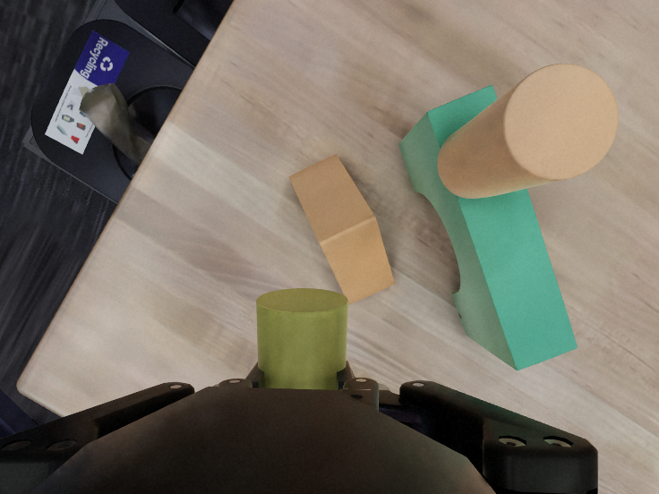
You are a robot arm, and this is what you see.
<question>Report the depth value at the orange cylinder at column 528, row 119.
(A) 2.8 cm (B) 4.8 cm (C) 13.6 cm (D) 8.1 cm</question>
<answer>C</answer>
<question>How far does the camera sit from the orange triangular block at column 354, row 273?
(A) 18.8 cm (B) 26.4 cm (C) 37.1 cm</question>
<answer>B</answer>
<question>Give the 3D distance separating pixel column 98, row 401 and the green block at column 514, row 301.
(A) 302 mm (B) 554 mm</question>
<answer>A</answer>
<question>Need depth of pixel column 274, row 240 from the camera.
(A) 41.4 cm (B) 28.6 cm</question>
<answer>B</answer>
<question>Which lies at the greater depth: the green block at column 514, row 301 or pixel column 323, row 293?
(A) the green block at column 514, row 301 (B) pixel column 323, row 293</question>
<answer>A</answer>
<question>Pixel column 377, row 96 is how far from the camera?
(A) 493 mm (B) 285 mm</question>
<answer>B</answer>
